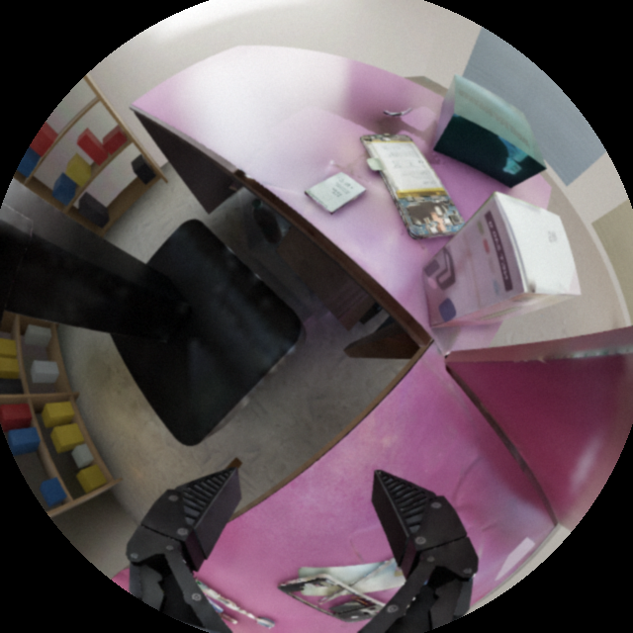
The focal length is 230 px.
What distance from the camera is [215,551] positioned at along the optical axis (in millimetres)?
149

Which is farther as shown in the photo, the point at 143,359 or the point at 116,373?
the point at 116,373

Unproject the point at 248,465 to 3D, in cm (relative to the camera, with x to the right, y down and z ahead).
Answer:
(-30.1, 66.0, 84.4)

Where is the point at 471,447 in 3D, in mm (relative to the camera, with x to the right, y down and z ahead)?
(154, 131, 167)

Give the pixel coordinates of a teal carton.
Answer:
[495, 133]

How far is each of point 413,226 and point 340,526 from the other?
0.306 metres

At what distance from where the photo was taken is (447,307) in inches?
6.16

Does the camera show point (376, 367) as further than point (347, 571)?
Yes

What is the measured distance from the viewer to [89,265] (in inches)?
10.07

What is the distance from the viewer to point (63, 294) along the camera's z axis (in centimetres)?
22.5

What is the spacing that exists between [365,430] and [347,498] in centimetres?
7.3

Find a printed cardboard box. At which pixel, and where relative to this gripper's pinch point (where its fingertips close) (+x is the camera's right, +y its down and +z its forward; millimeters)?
[535, 252], offset (128, -150, -54)

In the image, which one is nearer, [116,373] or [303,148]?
[303,148]

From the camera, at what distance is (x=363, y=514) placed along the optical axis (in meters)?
0.160

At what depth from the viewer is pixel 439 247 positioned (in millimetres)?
202

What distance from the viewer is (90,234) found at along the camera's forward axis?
0.305m

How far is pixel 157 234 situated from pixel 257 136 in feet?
3.929

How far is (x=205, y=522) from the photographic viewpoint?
0.068 metres

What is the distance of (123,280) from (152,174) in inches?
50.35

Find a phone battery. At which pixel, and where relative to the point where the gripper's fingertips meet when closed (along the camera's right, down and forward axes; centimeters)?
[331,198], offset (2.2, -23.2, 7.2)
